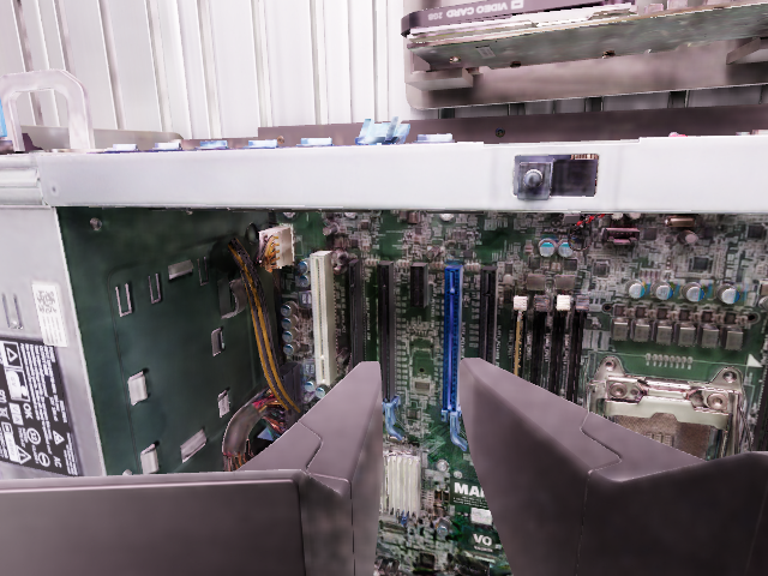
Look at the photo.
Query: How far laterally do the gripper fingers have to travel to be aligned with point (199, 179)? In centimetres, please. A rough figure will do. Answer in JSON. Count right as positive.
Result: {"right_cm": -6}
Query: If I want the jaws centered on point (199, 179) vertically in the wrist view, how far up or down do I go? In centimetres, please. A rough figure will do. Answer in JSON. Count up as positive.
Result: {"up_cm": 4}
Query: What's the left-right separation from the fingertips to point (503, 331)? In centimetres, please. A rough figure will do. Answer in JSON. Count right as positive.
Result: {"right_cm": 7}
